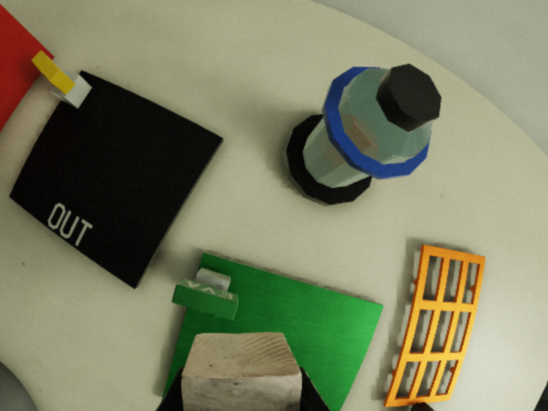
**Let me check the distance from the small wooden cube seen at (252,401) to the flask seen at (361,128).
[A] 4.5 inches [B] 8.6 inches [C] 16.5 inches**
A

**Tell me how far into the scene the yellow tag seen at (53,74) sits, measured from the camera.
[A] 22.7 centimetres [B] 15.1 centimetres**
B

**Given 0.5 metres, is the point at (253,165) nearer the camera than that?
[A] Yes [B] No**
A

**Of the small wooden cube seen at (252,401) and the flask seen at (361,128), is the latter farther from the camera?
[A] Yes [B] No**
A

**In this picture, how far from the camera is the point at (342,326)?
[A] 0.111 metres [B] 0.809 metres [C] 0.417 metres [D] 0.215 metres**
D

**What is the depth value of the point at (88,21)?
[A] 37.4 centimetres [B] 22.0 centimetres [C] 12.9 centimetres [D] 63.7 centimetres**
B

